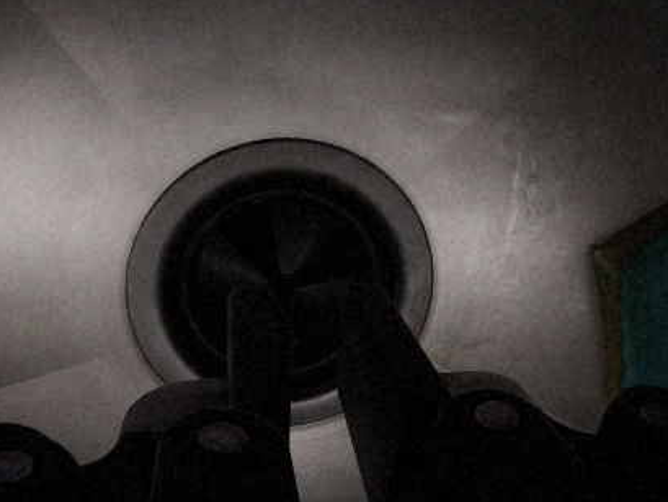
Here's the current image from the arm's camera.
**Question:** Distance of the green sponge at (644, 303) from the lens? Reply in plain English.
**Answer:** It's 7.6in away.

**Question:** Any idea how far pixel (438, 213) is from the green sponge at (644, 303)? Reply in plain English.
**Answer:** The distance is about 4.0in.

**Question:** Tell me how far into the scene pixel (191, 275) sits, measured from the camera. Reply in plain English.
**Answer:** I'd say 7.4in.

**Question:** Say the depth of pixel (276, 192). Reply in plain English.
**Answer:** Estimated at 7.2in.

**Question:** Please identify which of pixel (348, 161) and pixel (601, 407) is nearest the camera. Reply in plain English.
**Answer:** Pixel (348, 161) sits closer.

